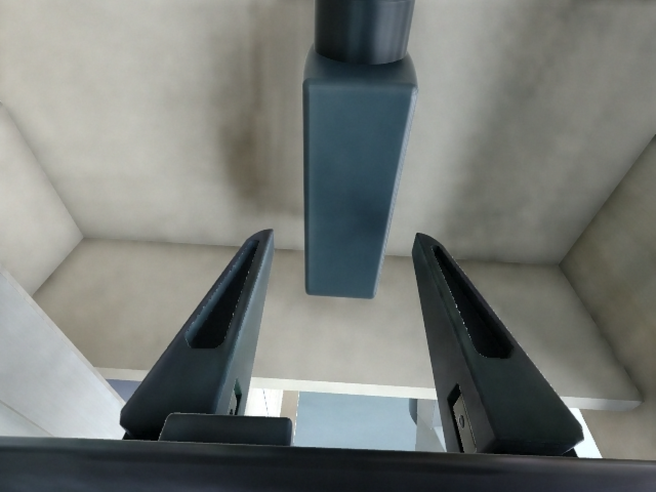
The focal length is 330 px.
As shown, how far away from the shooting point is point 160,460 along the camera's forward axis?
0.044 metres

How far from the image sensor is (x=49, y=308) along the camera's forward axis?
0.606 feet

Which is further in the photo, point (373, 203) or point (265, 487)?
point (373, 203)

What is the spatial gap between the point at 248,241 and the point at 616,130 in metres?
0.182

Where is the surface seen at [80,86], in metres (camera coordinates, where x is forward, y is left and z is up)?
(0.160, 0.118, 0.076)

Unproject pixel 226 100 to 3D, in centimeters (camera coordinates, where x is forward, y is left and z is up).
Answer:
(16.1, 4.9, 7.0)

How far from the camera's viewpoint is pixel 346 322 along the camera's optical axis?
0.185 m

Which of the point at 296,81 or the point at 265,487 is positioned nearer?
the point at 265,487

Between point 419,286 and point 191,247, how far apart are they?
0.546 feet

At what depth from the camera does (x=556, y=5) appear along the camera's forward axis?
131mm

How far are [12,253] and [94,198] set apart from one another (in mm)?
49

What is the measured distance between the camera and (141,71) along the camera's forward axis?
0.154m

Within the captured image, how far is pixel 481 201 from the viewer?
0.193 m

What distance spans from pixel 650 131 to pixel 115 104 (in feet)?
0.857

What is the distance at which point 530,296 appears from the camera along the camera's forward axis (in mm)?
204

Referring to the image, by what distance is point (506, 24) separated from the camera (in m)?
0.135

